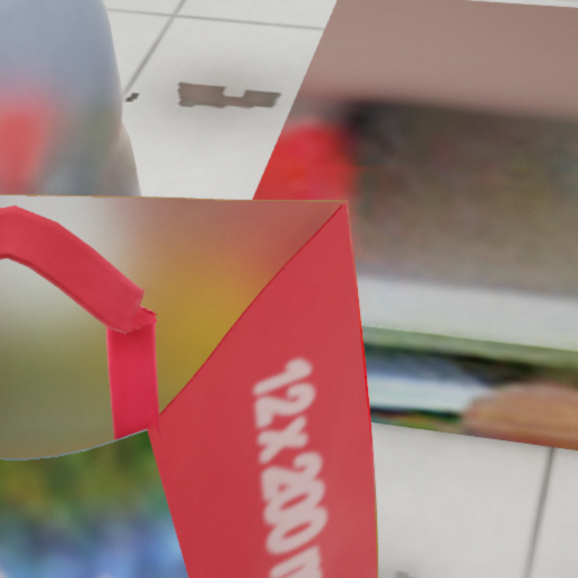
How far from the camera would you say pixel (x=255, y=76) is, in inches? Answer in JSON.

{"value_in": 47.6}

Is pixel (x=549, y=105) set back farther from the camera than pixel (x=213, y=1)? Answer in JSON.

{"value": false}

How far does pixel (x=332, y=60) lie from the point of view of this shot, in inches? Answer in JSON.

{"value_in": 41.7}

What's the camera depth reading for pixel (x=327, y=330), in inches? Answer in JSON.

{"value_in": 24.0}

